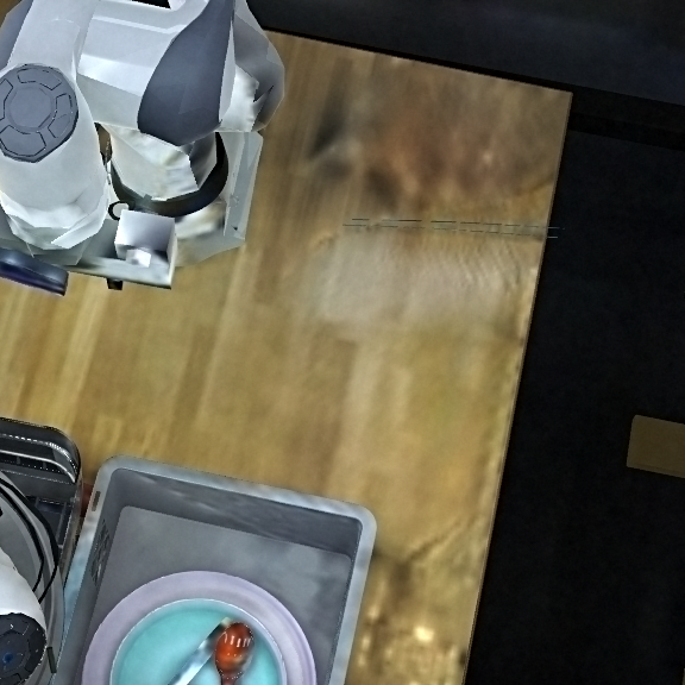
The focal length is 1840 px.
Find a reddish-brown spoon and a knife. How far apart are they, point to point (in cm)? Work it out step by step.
Reddish-brown spoon: at (234, 659), depth: about 194.1 cm
Knife: at (203, 647), depth: about 194.6 cm
Difference in the image plane: about 3.5 cm
Depth difference = 194.6 - 194.1 = 0.5 cm
Distance = sqrt(difference in the image plane^2 + depth difference^2) = sqrt(3.5^2 + 0.5^2) = 3.5 cm
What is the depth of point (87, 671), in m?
1.931
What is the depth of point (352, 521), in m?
1.908
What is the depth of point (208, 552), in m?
2.002
